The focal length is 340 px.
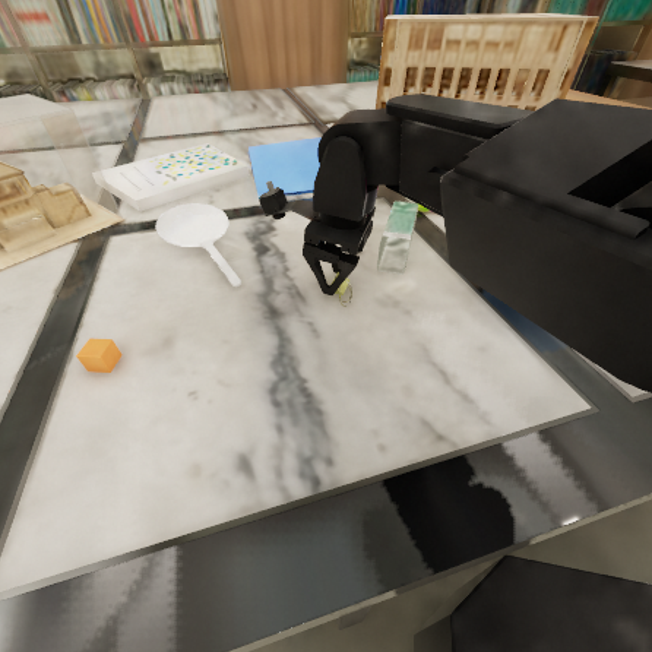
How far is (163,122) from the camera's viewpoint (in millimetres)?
1152

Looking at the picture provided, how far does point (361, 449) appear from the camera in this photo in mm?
318

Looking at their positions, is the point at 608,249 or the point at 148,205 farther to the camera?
the point at 148,205

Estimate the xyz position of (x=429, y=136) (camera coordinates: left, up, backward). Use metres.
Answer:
(-0.081, 0.150, -0.274)

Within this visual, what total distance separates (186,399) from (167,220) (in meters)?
0.36

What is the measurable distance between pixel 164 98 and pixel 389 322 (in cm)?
154.9

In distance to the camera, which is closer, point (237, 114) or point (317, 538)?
point (317, 538)

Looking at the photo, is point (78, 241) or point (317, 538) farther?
point (78, 241)

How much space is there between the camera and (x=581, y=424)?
13.25 inches

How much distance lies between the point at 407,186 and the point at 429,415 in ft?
0.73

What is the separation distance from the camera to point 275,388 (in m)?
0.37

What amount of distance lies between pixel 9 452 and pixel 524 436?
0.48 m

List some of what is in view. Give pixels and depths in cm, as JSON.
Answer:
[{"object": "clear rectangular container", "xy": [391, 252], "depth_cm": 49.1}, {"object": "orange cube", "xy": [97, 360], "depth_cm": 36.7}, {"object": "white round utensil", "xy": [182, 230], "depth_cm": 59.4}, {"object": "white book", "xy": [158, 187], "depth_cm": 69.6}]

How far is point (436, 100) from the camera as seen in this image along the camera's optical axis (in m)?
0.30

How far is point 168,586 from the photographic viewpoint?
0.24 metres

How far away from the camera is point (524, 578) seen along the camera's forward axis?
352 millimetres

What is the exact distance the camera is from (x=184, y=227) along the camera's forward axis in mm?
599

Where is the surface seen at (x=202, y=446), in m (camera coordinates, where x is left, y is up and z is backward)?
(0.116, -0.113, -0.320)
